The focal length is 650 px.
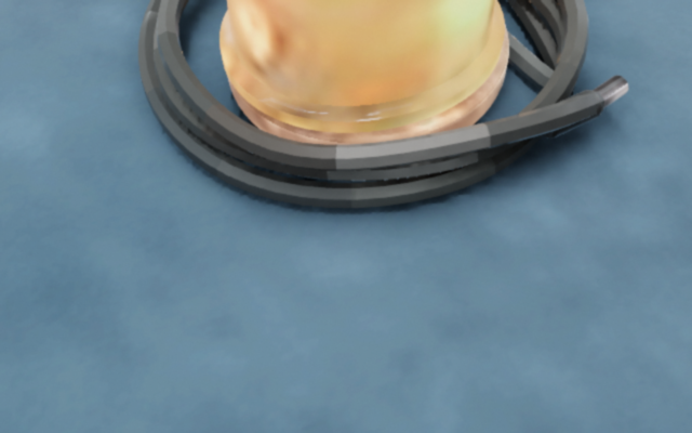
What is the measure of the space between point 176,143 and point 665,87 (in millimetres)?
128

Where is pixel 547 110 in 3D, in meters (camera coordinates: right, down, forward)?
(0.045, -0.024, 0.146)

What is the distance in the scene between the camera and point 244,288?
0.143m

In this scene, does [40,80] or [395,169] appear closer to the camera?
[395,169]

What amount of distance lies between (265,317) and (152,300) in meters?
0.026

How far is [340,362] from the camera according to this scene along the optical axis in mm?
132

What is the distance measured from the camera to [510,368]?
129 millimetres

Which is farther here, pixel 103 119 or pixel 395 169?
pixel 103 119

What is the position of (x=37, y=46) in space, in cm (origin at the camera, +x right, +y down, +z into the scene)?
(-9.2, -5.1, 19.6)

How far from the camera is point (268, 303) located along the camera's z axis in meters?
0.141

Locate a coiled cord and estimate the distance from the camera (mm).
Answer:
(173, 95), 166 mm

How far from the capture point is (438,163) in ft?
0.482

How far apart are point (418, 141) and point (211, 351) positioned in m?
0.063

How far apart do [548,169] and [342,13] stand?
0.063m

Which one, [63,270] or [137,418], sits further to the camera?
[63,270]

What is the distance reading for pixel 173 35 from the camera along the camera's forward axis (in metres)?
0.173

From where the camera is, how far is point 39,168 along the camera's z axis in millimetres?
167

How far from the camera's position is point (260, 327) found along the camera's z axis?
13.7 centimetres
